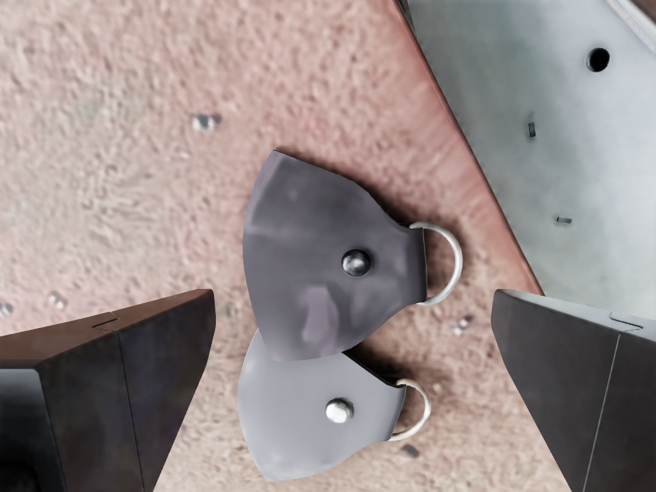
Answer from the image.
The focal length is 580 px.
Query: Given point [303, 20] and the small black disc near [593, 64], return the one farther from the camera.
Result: the small black disc near [593, 64]
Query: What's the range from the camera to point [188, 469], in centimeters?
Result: approx. 20.4 centimeters
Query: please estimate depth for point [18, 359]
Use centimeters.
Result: approx. 7.5 centimeters
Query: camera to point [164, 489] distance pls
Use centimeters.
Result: approx. 20.8 centimeters
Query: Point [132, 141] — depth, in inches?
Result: approx. 6.2 inches
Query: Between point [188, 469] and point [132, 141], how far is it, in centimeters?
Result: approx. 11.6 centimeters
